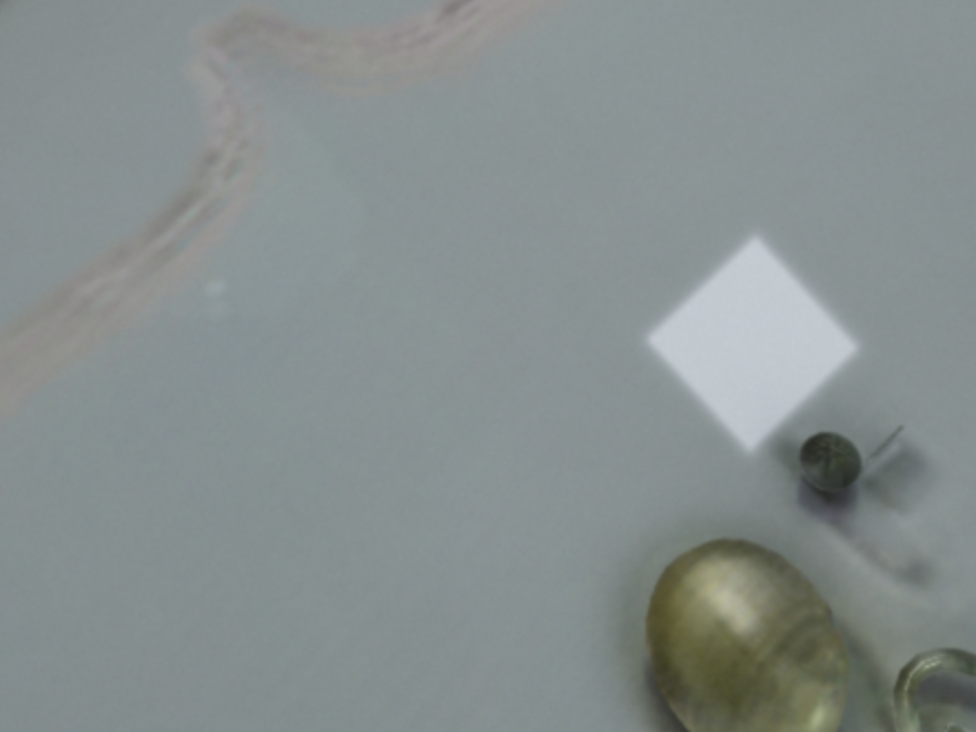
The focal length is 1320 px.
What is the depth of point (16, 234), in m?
0.181
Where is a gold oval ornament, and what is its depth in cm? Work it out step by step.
Pixel: (761, 635)
Edges: (664, 696), (832, 612)
Apparent span = sqrt((832 - 664)**2 + (696 - 612)**2) = 188 px
Physical span ~ 1.9 cm
Depth = focal length * physical span / apparent span = 1320 * 1.9 / 188 = 13.3 cm
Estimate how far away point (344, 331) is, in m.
0.164
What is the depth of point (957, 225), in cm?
15.5
